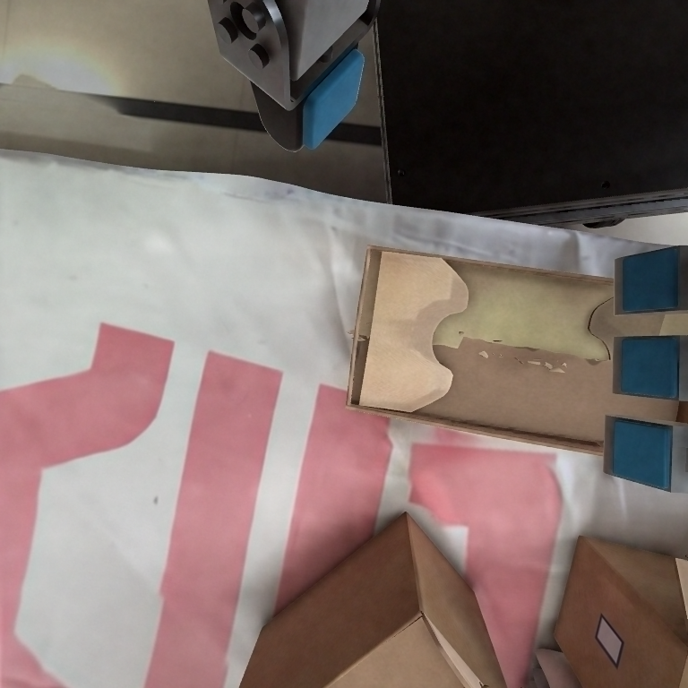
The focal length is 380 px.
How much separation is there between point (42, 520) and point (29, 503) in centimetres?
2.6

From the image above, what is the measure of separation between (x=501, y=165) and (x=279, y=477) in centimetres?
45.6

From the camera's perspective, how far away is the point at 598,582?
0.337 metres

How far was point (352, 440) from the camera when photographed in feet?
1.308

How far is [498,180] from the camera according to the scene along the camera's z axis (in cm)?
47.2

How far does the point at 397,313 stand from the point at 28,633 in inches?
22.53

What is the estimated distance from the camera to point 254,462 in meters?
0.410

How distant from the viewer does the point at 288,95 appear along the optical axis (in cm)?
8.4

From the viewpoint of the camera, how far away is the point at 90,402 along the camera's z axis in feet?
1.392

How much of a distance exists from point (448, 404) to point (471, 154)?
0.365m

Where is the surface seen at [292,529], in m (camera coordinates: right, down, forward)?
(-0.055, 0.200, 0.409)

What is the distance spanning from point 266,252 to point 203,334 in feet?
0.366

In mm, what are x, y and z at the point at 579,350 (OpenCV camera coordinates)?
(152, 4, 246)

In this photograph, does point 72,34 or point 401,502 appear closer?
point 401,502

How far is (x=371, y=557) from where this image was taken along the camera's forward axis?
14.35 inches

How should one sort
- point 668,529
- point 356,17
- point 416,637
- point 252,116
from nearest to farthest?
1. point 356,17
2. point 416,637
3. point 668,529
4. point 252,116

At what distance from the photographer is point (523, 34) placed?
46.2 cm

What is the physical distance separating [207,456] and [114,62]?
0.993 metres

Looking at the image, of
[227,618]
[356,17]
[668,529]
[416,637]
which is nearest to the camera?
[356,17]

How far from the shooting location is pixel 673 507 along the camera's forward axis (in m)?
0.373

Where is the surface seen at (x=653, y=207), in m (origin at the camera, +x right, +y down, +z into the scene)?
(0.444, -0.196, 0.545)

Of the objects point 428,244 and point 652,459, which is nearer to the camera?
point 652,459

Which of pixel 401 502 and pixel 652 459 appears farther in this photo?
pixel 401 502
